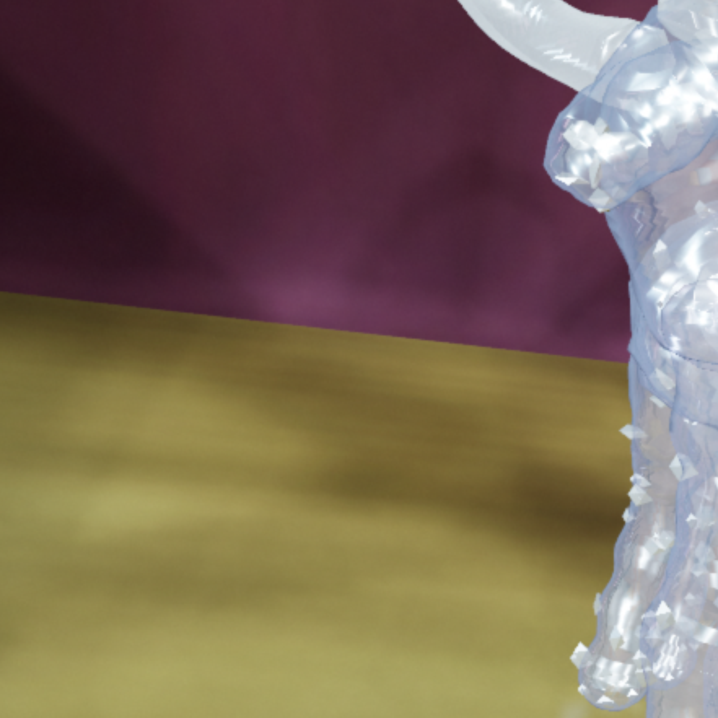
Question: How far from the camera would you say the spot at pixel (20, 445) is? No need to be exact.
Answer: roughly 27 cm

Question: How far from the camera would you say the spot at pixel (339, 643) is? No need to be exact.
Answer: roughly 21 cm

Question: How far from the camera would you say the spot at pixel (51, 168) is? No need to be exact.
Answer: roughly 36 cm

Question: How far from the camera would you say the spot at pixel (201, 632) is? No need to be exact.
Answer: roughly 21 cm

Question: How far from the camera would you say the spot at pixel (103, 582) is? No need to be exact.
Answer: roughly 22 cm

Question: How far from the camera would you say the spot at pixel (512, 240) is? No need to be exact.
Answer: roughly 36 cm

Question: Give me the depth of the spot at pixel (445, 295). No need to be exact.
Answer: roughly 37 cm

